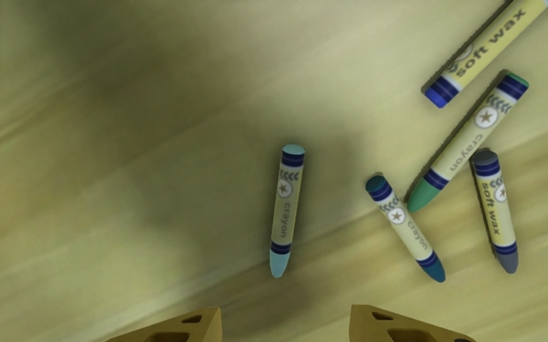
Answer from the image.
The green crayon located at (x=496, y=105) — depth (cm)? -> 16.8 centimetres
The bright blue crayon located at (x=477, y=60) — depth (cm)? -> 15.9 centimetres
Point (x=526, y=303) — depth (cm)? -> 23.1 centimetres
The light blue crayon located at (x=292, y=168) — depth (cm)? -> 17.9 centimetres
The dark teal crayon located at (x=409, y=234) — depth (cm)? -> 19.6 centimetres
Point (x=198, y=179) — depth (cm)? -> 19.3 centimetres
